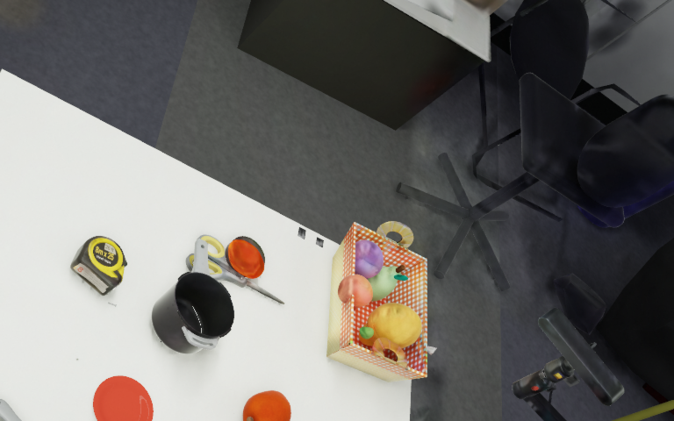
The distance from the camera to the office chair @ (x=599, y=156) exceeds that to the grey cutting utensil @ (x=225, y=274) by 1.22 m.
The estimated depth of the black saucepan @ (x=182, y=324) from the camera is 1.49 m.
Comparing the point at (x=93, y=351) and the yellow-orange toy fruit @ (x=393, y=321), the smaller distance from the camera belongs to the point at (x=93, y=351).
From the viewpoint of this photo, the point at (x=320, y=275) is 1.85 m away.
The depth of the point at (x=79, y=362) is 1.44 m.
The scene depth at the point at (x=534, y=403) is 1.65 m.
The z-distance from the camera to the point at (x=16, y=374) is 1.37 m.
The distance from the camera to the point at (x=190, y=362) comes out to 1.57 m.
